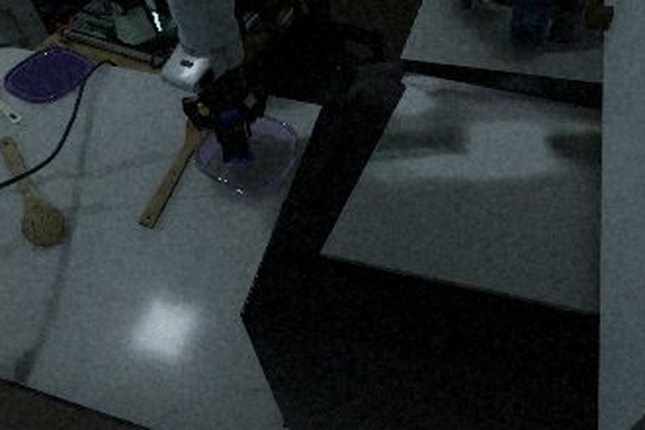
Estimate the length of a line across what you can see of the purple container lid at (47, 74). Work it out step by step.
Physical size ≈ 16.9 cm
Edge pixels: (15, 97), (81, 52)
Apparent size = √((81 − 15)² + (97 − 52)²) = 80 px
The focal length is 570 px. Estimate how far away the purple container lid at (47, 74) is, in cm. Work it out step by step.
Distance = focal length × physical size / apparent size = 570 × 16.9 / 80 = 120.4 cm
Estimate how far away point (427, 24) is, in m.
1.326
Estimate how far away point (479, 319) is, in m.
0.490
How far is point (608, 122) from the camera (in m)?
0.560
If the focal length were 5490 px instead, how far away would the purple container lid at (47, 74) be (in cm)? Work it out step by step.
Distance = focal length × physical size / apparent size = 5490 × 16.9 / 80 = 1159.8 cm
